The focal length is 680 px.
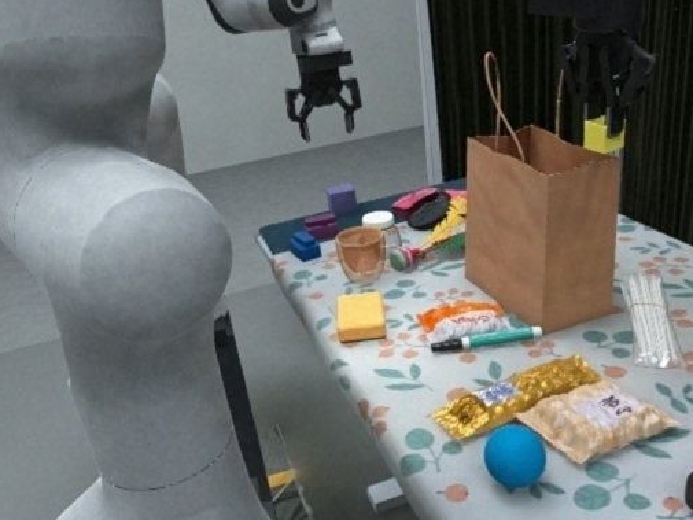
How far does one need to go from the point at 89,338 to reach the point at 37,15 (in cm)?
18.8

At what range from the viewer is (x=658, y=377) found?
2.603ft

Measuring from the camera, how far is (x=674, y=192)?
51.82 inches

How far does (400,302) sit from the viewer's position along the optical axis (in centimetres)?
104.0

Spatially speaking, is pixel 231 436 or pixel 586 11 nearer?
pixel 231 436

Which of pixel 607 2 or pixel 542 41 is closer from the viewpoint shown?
pixel 607 2

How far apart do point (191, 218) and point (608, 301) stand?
699mm

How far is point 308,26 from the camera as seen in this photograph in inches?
47.30

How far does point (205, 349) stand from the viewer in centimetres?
49.2

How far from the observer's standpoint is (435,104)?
1644mm

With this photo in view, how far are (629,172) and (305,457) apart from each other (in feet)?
3.547

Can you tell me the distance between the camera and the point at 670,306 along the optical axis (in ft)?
3.051

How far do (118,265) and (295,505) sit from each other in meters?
1.432

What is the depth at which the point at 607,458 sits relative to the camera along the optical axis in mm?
687

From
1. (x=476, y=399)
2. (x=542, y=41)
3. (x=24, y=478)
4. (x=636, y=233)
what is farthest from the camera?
(x=24, y=478)

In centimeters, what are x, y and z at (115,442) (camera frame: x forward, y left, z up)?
(49.2, 16.6, -13.2)

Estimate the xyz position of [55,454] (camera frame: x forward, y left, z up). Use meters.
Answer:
(1.976, 0.842, -0.564)
